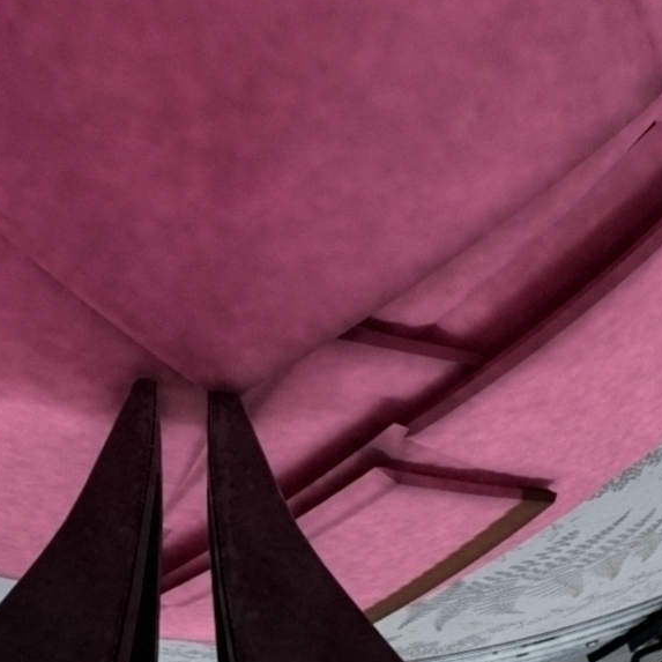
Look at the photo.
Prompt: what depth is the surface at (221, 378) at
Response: Approx. 3.6 in.

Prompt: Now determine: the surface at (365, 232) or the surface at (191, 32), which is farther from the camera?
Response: The surface at (365, 232).

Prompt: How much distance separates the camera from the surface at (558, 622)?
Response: Approx. 12.2 in.

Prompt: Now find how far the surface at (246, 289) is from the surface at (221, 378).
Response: Approx. 0.7 in.

